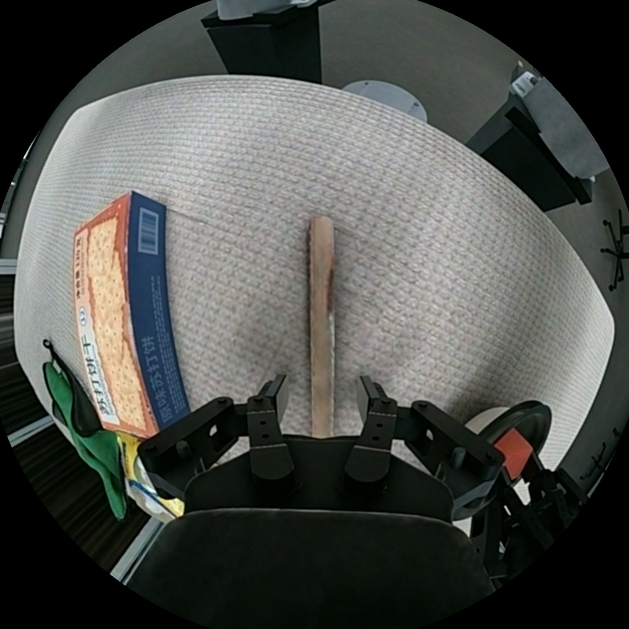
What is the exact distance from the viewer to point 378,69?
2.384ft

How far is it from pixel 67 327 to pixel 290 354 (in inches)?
12.87

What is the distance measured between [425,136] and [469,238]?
3.93 inches

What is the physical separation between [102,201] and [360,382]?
1.095 ft

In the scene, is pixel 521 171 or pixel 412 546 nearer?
pixel 412 546

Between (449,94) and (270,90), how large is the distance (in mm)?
1488

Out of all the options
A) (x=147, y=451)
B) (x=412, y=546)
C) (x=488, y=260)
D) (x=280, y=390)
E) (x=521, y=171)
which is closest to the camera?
(x=412, y=546)

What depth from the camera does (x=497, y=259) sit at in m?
0.150

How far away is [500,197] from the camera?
143 mm

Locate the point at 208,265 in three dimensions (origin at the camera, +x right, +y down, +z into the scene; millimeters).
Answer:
(-83, -39, 163)

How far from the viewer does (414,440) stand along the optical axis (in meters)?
0.096

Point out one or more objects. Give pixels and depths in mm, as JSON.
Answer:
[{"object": "wooden stick", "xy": [322, 352], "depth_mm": 149}]

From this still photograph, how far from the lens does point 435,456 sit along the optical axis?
7.6 centimetres

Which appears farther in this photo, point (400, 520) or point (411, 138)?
point (411, 138)

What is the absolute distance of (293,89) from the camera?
143mm

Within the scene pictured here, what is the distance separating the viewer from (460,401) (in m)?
0.164

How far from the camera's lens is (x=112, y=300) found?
120mm

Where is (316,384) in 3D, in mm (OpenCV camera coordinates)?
(1, 49, 153)
